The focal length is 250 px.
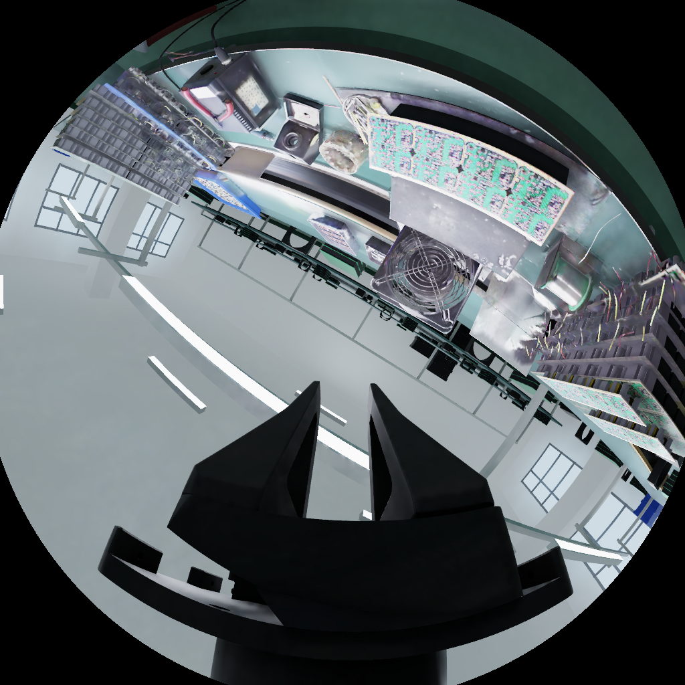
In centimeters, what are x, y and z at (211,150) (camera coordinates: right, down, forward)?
(-47.4, -69.4, 61.9)

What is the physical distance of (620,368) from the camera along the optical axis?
0.700 ft

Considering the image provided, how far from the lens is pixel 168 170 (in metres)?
0.553

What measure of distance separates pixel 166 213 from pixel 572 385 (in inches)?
80.28

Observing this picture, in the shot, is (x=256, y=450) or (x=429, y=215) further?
(x=429, y=215)

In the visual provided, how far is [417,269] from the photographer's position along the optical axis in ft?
1.470

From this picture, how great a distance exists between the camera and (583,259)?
0.868 ft

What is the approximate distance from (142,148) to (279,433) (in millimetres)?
921

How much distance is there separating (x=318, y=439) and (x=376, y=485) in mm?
571

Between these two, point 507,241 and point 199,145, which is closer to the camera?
point 507,241

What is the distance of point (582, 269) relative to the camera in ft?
1.005

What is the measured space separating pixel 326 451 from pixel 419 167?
2.109ft

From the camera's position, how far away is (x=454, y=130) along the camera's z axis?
215mm

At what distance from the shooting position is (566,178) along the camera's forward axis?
16.7cm

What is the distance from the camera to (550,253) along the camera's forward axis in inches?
13.42

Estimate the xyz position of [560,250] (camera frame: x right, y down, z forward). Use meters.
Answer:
(0.413, -0.175, 0.321)

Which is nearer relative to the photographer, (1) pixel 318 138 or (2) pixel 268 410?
(1) pixel 318 138
